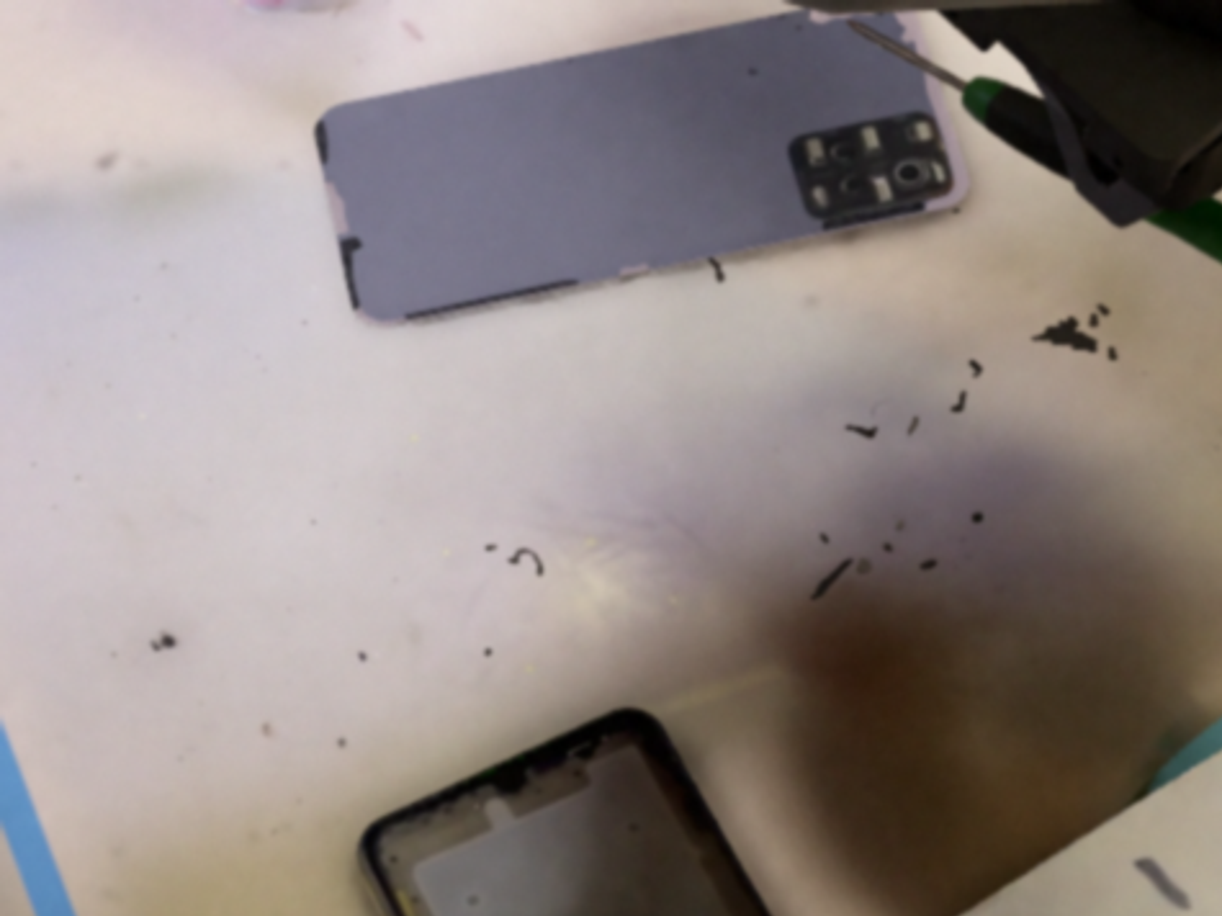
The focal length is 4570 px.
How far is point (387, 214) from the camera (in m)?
1.165
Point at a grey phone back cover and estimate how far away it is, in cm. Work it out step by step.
Pixel: (647, 199)
Edge pixels: (332, 221), (943, 95)
Span in the image = √((943 − 332)² + (221 − 95)²) = 624 px
Actual span ≈ 16.0 cm
Depth = focal length × actual span / span in the image = 4570 × 16.0 / 624 = 117.2 cm
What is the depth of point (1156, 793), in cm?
106.1
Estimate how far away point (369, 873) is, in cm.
105.1
